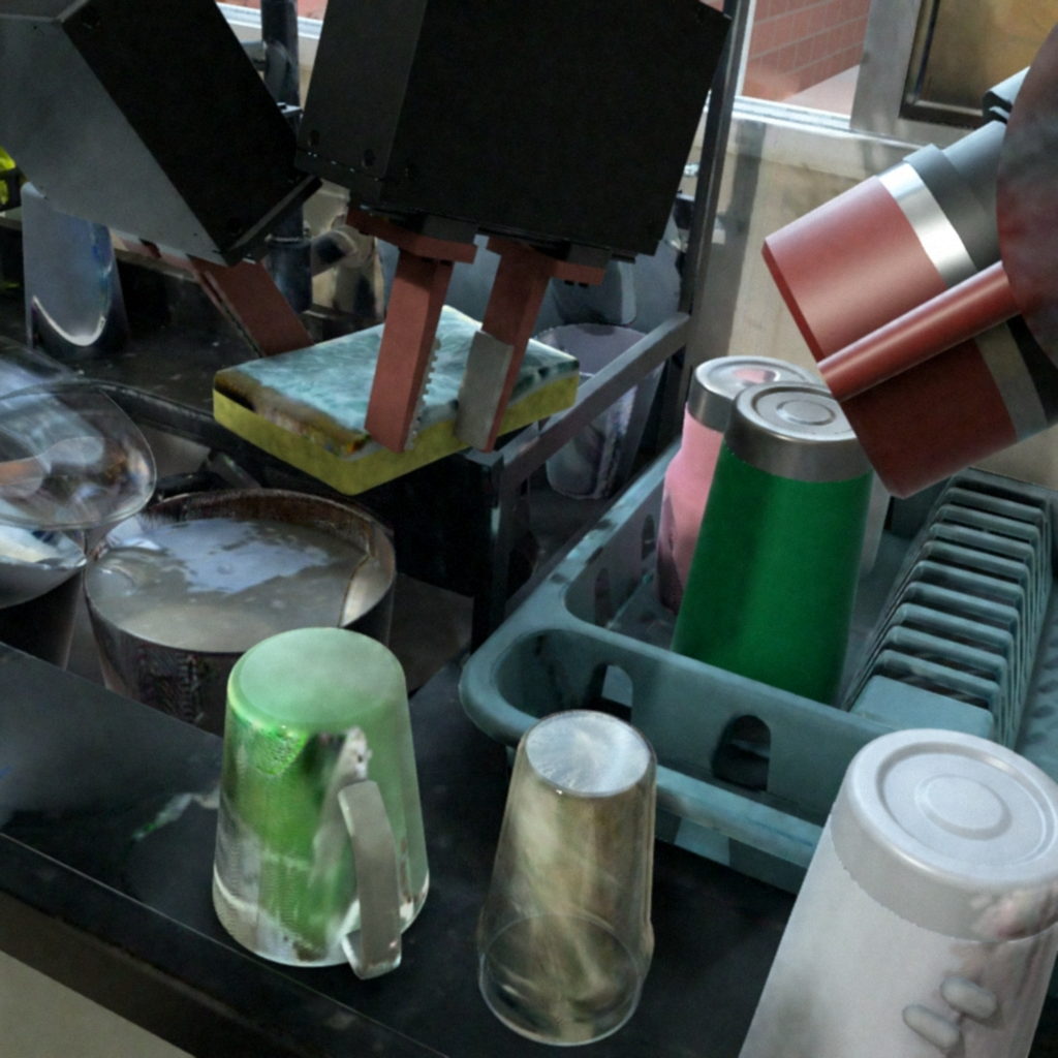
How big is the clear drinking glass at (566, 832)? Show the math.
Real span ≈ 13.1 cm
Edges: (563, 1045), (569, 711)
Span in pixels = √((569 − 563)² + (1045 − 711)²) = 334 px
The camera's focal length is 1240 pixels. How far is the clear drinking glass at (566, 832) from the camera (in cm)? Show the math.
Distance from the camera = focal length × real span / span in pixels = 1240 × 13.1 / 334 = 48.6 cm
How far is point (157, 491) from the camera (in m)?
0.916
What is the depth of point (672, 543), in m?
0.708
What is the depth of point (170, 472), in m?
0.973
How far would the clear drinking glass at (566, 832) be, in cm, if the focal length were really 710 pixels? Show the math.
Distance from the camera = focal length × real span / span in pixels = 710 × 13.1 / 334 = 27.8 cm
